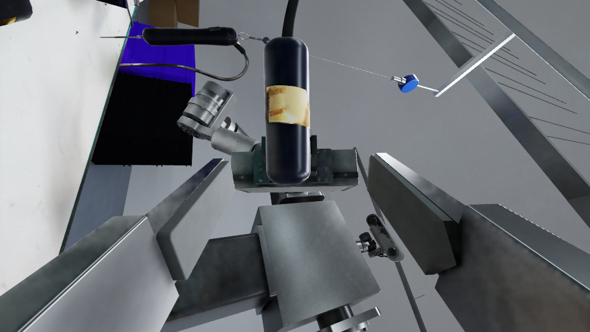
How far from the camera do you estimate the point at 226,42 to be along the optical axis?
48.5 cm

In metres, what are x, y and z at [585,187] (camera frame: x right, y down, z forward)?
(0.839, 0.061, 0.563)

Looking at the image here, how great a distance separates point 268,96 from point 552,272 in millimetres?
113

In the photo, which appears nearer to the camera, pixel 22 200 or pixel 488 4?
pixel 22 200

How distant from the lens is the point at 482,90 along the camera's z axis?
777 mm

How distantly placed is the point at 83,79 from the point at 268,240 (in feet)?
1.62

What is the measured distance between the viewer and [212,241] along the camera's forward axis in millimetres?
448

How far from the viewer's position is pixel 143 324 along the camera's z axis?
37mm

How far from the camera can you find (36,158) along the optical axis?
0.869 feet

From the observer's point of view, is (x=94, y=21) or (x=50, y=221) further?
(x=94, y=21)

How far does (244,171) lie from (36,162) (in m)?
0.29

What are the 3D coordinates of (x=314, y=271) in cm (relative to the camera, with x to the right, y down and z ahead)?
(4.5, 24.7, 45.8)

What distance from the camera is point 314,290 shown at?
0.43 meters

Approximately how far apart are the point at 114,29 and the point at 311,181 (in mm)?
651

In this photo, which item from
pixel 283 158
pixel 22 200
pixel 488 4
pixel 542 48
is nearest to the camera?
pixel 283 158

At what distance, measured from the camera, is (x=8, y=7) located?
0.546 ft

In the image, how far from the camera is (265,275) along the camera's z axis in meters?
0.42
